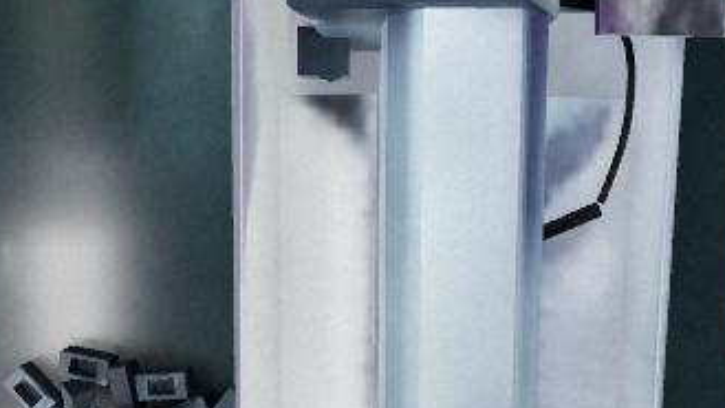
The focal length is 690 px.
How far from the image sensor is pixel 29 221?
27.2 cm

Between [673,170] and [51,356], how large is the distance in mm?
236

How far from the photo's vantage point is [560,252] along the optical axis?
6.75 inches

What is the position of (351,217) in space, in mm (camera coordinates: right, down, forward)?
(-3, 4, 174)

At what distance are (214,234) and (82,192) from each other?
0.05 metres

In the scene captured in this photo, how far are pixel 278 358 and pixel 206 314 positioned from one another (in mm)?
91

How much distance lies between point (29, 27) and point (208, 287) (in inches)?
4.63

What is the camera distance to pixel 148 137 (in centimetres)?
26.5

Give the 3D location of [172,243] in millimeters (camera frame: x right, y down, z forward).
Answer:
(-72, 15, 266)

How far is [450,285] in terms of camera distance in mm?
136

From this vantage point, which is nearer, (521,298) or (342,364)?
(521,298)

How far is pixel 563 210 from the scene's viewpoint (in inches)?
6.72

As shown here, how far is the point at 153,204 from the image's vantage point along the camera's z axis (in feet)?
0.87

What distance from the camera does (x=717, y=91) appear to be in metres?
0.24

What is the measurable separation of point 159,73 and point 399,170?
15.4 cm

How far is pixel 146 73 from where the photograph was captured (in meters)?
0.26

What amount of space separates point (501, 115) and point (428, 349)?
0.05 meters

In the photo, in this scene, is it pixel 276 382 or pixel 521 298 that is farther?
pixel 276 382

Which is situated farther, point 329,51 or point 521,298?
point 329,51

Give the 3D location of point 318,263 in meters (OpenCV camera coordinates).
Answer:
(-0.011, 0.016, 0.178)

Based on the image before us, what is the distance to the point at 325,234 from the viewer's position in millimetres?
177
